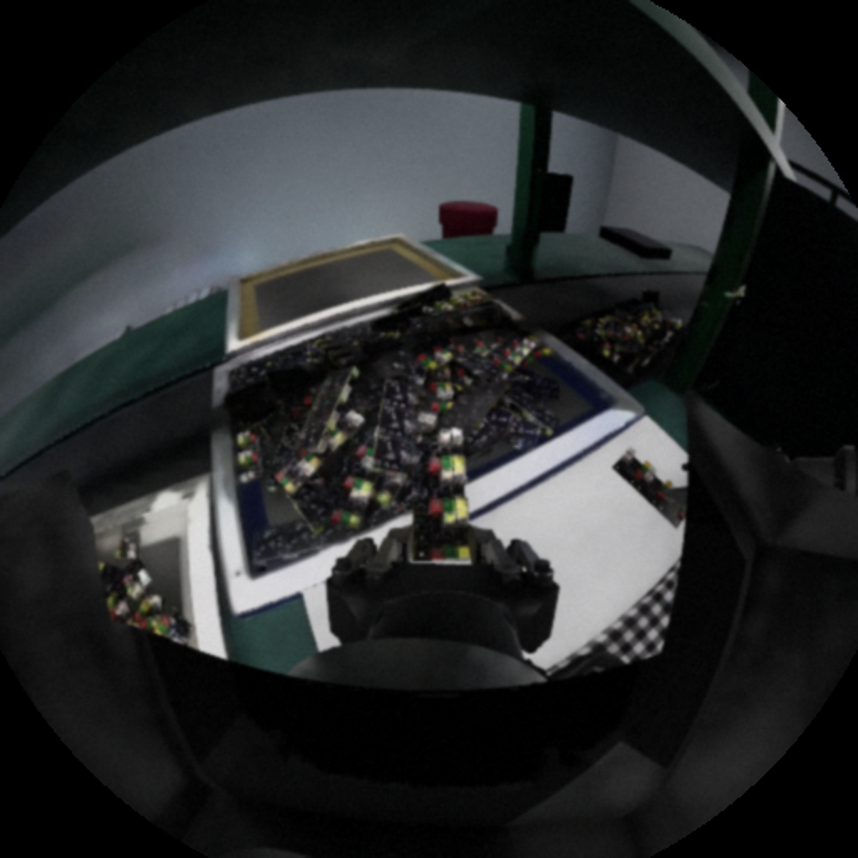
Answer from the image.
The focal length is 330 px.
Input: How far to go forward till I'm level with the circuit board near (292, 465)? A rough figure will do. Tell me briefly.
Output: About 8 centimeters, forward only.
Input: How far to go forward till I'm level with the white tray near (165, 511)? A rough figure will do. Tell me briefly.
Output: About 5 centimeters, forward only.
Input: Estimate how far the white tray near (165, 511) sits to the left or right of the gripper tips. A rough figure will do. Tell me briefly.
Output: Should be 31 centimeters to the left.
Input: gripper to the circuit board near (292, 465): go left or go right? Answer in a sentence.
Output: The answer is left.
